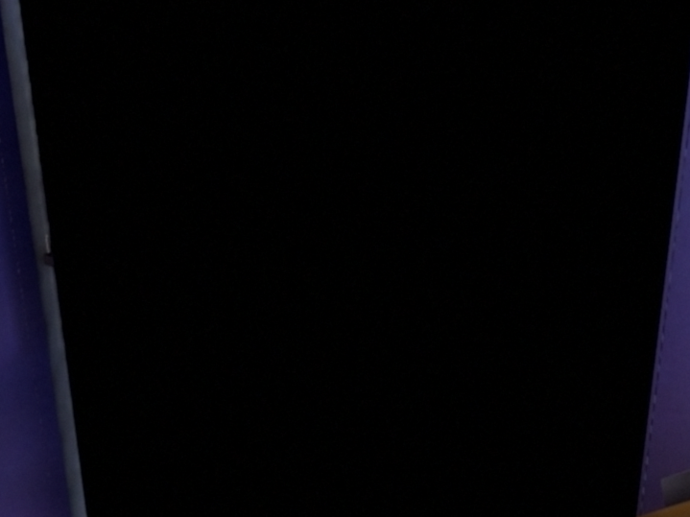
The distance between the camera and pixel [182, 214] comes out to 9 ft.
The z-distance from the camera to pixel [518, 407] is 11 ft.
Of pixel [669, 506] and pixel [177, 199], the one farther from the camera is pixel [669, 506].
Pixel [495, 246] sits 10 ft from the camera.
The range from the camera to pixel [354, 389] is 10 ft.
Measured point to point, pixel [177, 199] and pixel [669, 506] are 4 ft apart.
The z-distance from the camera to pixel [484, 418] is 11 ft.
